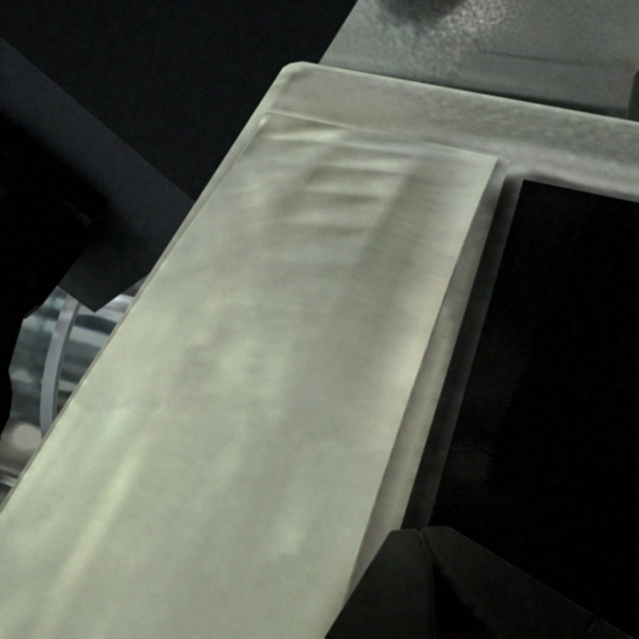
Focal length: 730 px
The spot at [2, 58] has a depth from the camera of 280 millimetres.
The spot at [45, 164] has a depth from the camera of 309 millimetres.
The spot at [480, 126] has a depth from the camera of 173 millimetres.
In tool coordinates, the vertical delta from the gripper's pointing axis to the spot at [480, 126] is 66 millimetres up.
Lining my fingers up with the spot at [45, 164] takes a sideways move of 129 millimetres left.
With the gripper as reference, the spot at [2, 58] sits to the left.
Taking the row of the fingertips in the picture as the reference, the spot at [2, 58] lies above it.
